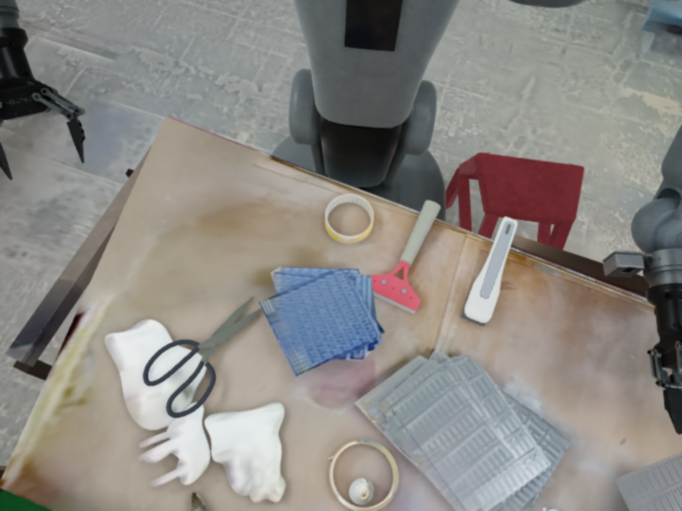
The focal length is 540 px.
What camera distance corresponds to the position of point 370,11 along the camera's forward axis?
690mm

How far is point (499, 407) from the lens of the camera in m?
0.806

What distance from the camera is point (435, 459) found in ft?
2.533

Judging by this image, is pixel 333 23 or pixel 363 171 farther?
pixel 363 171

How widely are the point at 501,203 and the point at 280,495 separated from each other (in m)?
0.894

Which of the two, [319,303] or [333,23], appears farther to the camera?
[319,303]

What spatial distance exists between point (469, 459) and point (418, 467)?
0.074m

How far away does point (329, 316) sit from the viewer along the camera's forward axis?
81.0 centimetres

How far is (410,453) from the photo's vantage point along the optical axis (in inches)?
30.56

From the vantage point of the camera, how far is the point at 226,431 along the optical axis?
2.600ft

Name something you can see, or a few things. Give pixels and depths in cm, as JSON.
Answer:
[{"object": "large scissors", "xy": [210, 346], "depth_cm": 84.3}, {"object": "red stool", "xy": [533, 192], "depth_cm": 136.4}, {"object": "silver sheets", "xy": [486, 451], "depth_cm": 77.9}]

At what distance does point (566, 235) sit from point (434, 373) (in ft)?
2.390

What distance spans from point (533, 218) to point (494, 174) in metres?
0.150

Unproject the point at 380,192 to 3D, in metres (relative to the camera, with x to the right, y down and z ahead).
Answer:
(0.108, -0.171, 1.471)

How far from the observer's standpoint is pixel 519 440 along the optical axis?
789mm

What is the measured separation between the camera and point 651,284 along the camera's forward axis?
31.40 inches

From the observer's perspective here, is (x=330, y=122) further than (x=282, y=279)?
Yes

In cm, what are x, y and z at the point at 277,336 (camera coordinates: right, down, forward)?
(-9.4, 12.1, 80.1)
